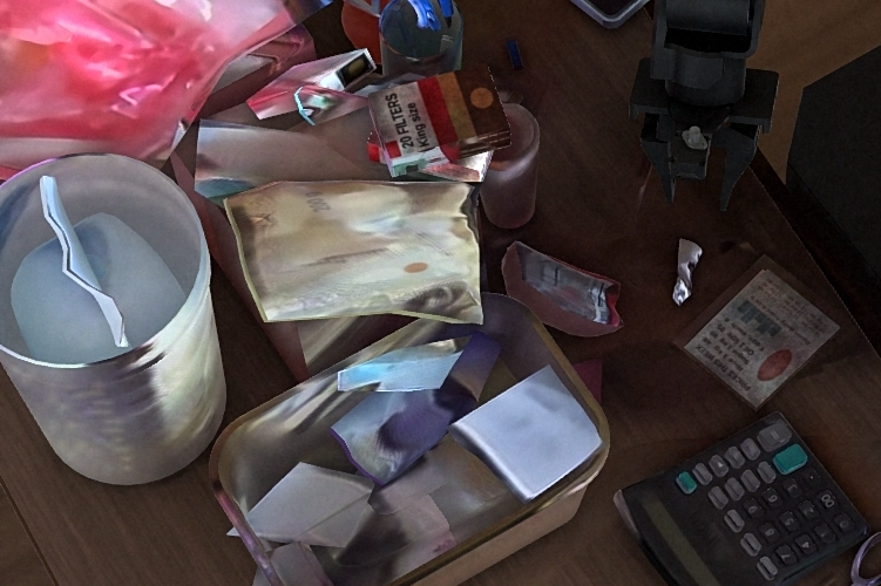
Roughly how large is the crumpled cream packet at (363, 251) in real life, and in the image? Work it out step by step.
Real size: about 16.8 cm
Edges: (238, 250), (478, 253)
Size in the image = sqrt((478 - 238)^2 + (253 - 250)^2) = 240 px
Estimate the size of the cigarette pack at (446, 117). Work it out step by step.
Real size: about 9.0 cm
Edges: (377, 136), (500, 103)
Size in the image = sqrt((500 - 377)^2 + (136 - 103)^2) = 127 px
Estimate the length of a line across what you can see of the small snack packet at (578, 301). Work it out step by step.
Real size: about 9.8 cm
Edges: (502, 270), (621, 319)
Size in the image = sqrt((621 - 502)^2 + (319 - 270)^2) = 129 px
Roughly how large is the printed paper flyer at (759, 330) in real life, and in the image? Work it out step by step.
Real size: about 8.6 cm
Edges: (723, 292), (798, 370)
Size in the image = sqrt((798 - 723)^2 + (370 - 292)^2) = 108 px
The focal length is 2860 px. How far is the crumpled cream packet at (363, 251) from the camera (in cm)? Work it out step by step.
Depth = focal length * real size / size in the image = 2860 * 16.8 / 240 = 200.2 cm
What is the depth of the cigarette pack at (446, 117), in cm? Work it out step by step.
Depth = focal length * real size / size in the image = 2860 * 9.0 / 127 = 202.7 cm
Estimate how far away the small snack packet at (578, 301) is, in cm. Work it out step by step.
Depth = focal length * real size / size in the image = 2860 * 9.8 / 129 = 217.3 cm
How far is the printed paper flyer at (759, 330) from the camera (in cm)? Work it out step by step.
Depth = focal length * real size / size in the image = 2860 * 8.6 / 108 = 227.7 cm
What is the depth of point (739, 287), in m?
2.154
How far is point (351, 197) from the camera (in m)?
2.016
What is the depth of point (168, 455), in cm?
205.7
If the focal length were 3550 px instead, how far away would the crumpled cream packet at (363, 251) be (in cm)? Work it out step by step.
Depth = focal length * real size / size in the image = 3550 * 16.8 / 240 = 248.5 cm
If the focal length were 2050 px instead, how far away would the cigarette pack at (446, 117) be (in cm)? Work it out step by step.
Depth = focal length * real size / size in the image = 2050 * 9.0 / 127 = 145.3 cm
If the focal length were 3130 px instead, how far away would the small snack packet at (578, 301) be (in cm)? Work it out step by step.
Depth = focal length * real size / size in the image = 3130 * 9.8 / 129 = 237.8 cm
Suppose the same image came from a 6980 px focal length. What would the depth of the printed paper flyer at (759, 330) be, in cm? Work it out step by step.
Depth = focal length * real size / size in the image = 6980 * 8.6 / 108 = 555.8 cm
